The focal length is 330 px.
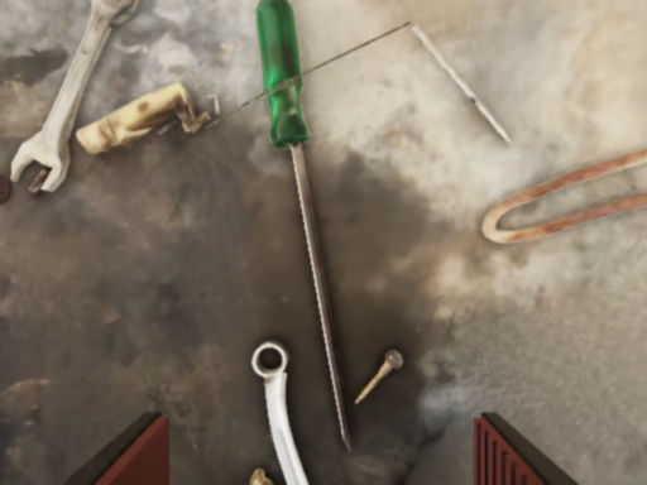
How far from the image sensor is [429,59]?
0.848 ft

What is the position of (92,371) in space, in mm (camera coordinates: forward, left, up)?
(248, 174, -97)

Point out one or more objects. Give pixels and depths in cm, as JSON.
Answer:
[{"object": "silver open end spanner", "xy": [114, 11], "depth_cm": 25.3}, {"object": "long screwdriver", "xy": [288, 110], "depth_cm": 23.2}, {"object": "silver ring spanner", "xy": [274, 398], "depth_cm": 23.5}]

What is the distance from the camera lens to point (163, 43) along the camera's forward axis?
0.258m

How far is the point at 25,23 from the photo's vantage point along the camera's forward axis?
0.849 ft

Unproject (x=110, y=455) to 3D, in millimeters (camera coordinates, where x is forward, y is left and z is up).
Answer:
(76, 49, -49)

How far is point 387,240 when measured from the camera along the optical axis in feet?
0.829

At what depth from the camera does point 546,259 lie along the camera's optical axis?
9.94 inches

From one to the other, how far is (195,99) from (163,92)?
0.023m

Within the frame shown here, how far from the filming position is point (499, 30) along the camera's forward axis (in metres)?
0.260

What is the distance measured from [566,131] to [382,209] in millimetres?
156

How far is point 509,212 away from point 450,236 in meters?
0.050

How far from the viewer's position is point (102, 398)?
24.7 cm

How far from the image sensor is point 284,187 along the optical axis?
25.4cm

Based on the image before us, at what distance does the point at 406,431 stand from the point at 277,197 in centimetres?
20.1
